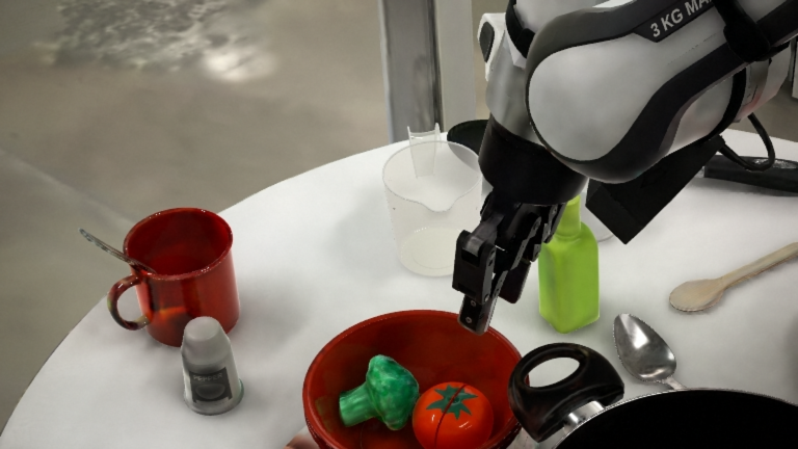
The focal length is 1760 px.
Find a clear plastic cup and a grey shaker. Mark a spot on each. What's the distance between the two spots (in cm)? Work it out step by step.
Clear plastic cup: at (435, 212), depth ≈ 138.7 cm
Grey shaker: at (209, 375), depth ≈ 132.3 cm
Offset in the image plane ≈ 21.1 cm
Depth offset = 138.7 - 132.3 = 6.4 cm
Total distance = √(offset in the image plane² + depth offset²) = √(21.1² + 6.4²) = 22.0 cm
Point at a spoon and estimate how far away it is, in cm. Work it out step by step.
Pixel: (636, 341)
Opposite edges: (618, 315), (665, 385)
Span in pixels = √((665 - 618)² + (385 - 315)²) = 84 px
Real span ≈ 6.8 cm
Depth = focal length · real span / span in pixels = 1760 · 6.8 / 84 = 142.5 cm
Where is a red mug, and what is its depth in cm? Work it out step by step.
Pixel: (180, 252)
Opposite edges: (163, 210), (178, 346)
Span in pixels = √((178 - 163)² + (346 - 210)²) = 137 px
Real span ≈ 11.1 cm
Depth = focal length · real span / span in pixels = 1760 · 11.1 / 137 = 142.6 cm
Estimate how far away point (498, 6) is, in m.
3.11
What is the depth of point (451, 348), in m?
1.32
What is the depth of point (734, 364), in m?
1.35
